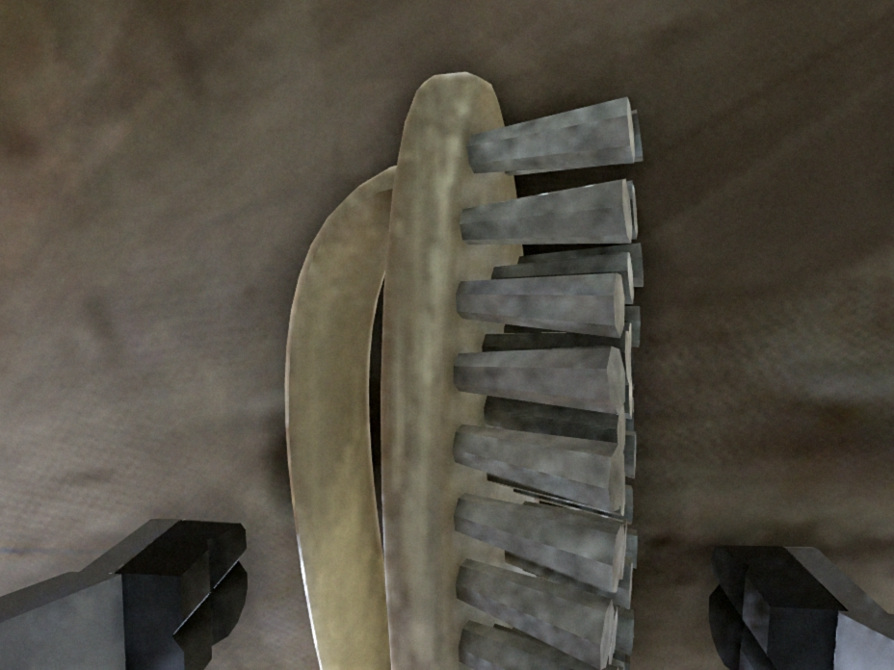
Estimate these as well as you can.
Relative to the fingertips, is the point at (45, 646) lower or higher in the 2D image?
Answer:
Lower
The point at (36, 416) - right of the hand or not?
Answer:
No
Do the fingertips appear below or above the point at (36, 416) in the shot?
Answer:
Below
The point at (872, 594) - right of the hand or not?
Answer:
Yes
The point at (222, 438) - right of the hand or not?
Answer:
No
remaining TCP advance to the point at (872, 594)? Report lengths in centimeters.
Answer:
~1.1 centimeters
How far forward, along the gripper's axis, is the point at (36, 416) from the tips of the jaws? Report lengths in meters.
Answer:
~0.007 meters
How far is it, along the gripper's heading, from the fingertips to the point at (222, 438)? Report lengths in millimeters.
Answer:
~7 millimeters
